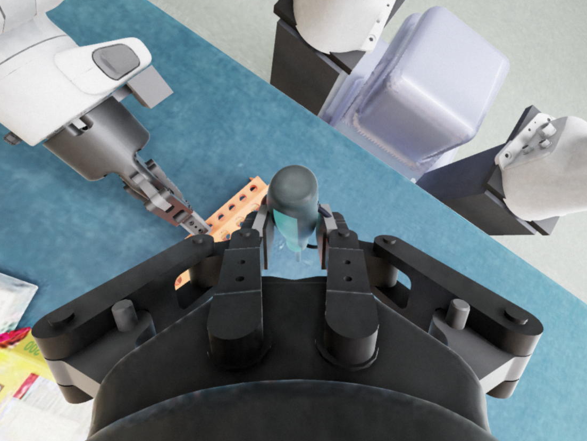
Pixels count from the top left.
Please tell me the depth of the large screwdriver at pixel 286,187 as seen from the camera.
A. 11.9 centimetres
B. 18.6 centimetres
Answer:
A
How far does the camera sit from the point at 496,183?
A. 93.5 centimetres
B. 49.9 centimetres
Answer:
B
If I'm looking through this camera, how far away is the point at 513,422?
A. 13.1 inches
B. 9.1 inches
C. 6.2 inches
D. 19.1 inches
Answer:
D
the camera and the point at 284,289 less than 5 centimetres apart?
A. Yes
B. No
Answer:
B
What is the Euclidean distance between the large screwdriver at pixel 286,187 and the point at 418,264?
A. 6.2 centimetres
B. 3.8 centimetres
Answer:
A
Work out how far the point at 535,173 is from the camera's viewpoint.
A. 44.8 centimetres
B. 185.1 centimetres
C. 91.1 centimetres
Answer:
A
